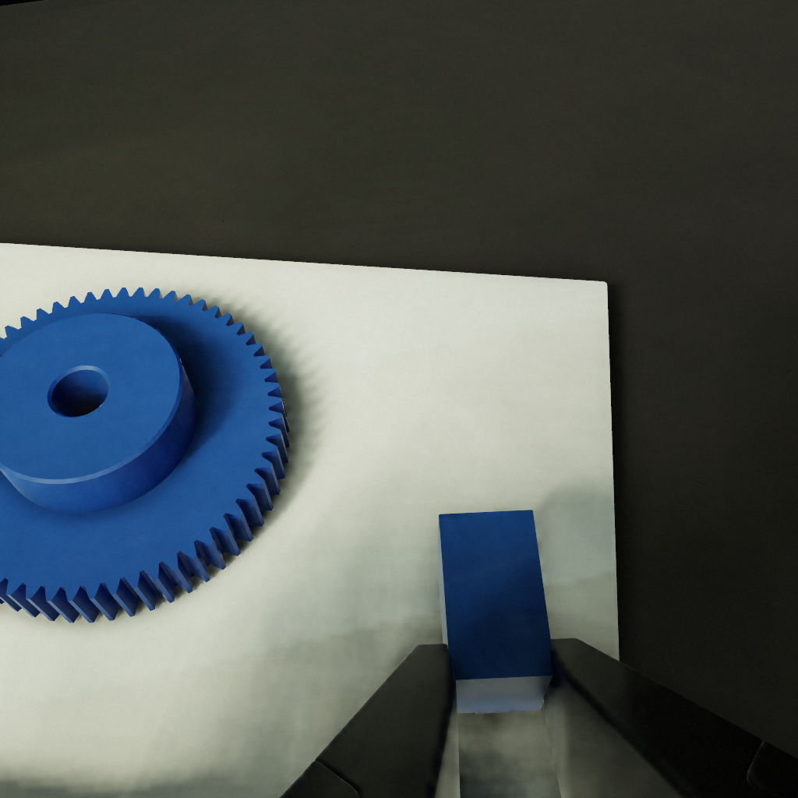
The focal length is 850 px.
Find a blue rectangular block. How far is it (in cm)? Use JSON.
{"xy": [511, 616], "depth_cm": 10.2}
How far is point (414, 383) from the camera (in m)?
0.160
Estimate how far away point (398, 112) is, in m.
0.214
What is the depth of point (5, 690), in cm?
13.1
